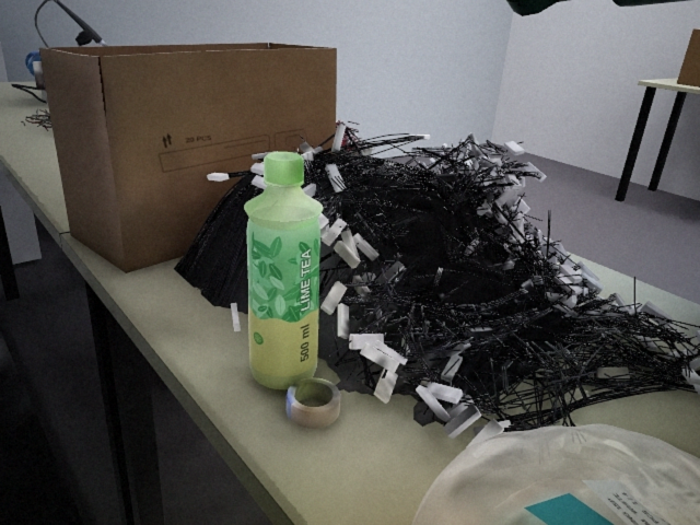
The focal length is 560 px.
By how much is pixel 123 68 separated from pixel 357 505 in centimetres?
51.0

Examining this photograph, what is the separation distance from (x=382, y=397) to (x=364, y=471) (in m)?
0.078

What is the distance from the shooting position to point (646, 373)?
57.9cm

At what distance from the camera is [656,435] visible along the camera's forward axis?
49.3 cm

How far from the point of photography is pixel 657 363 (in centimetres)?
56.2

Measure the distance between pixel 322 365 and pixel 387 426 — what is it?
101 millimetres

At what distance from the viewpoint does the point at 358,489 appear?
16.45 inches

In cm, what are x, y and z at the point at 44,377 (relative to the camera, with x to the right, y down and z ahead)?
(-90.5, 34.2, 166.0)

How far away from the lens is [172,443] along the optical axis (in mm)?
1456

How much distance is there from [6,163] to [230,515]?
2.880 ft

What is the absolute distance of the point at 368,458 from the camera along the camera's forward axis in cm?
44.6

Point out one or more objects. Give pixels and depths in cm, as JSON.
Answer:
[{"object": "green drink bottle", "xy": [280, 342], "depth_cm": 48.4}]

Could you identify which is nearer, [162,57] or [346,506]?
[346,506]

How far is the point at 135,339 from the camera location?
0.605m

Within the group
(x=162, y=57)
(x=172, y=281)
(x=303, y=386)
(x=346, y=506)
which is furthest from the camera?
(x=172, y=281)

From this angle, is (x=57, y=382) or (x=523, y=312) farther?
(x=57, y=382)

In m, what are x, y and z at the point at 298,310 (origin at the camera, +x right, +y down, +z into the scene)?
(-0.044, 0.040, 0.475)

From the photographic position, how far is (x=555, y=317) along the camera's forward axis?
0.655m
